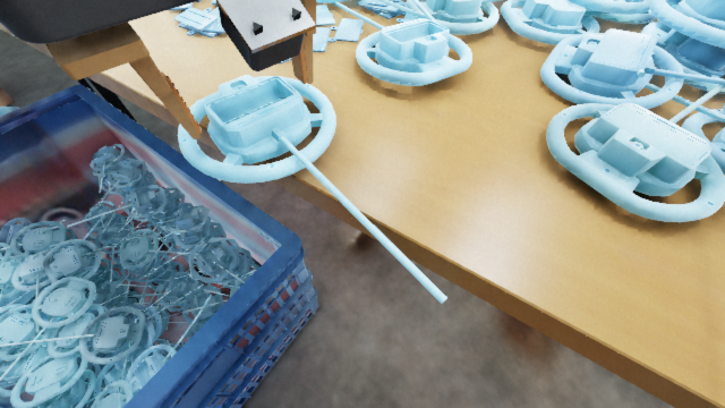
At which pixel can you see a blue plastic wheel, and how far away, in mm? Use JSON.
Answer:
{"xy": [43, 388], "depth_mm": 492}

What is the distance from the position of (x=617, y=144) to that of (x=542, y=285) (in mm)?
103

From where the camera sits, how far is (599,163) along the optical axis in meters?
0.177

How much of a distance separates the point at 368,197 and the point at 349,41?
7.77 inches

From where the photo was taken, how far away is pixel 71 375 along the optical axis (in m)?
0.519

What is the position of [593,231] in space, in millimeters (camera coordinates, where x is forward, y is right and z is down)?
(163, 136, 16)

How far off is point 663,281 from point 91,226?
4.254ft

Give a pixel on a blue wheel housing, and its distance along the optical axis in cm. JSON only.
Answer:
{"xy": [265, 129], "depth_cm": 17.4}

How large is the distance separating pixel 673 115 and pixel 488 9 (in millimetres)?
206

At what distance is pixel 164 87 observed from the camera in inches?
5.10

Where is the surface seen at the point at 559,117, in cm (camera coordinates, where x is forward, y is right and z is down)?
(20.2, 14.3, -6.3)

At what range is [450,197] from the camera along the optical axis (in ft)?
0.572

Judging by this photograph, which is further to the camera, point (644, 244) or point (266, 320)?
point (266, 320)

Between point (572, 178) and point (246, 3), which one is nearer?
point (246, 3)

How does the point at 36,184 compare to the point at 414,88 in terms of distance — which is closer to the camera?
the point at 414,88

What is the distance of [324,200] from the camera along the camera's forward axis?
0.591ft

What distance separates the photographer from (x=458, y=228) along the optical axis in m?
0.162

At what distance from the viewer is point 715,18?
23.0 centimetres

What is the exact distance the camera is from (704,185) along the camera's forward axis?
17.5 cm
